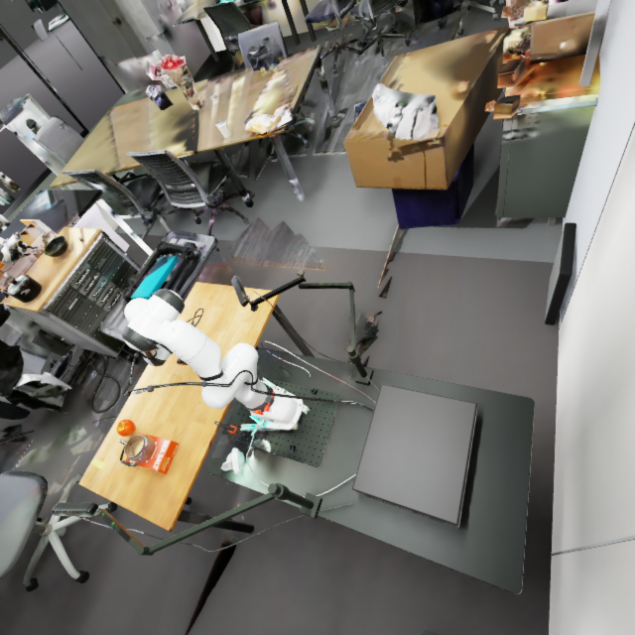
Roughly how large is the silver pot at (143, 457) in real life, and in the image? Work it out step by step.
Physical span: about 13.3 cm
Edges: (122, 451), (154, 449)
Apparent span = sqrt((154 - 122)^2 + (451 - 449)^2) = 32 px
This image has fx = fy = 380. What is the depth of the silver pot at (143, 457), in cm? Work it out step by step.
Depth = focal length * physical span / apparent span = 380 * 13.3 / 32 = 157.9 cm
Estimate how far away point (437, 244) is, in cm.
286.2
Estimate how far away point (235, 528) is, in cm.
202.0
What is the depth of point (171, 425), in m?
1.805
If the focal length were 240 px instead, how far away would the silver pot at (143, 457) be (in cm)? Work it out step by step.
Depth = focal length * physical span / apparent span = 240 * 13.3 / 32 = 99.8 cm
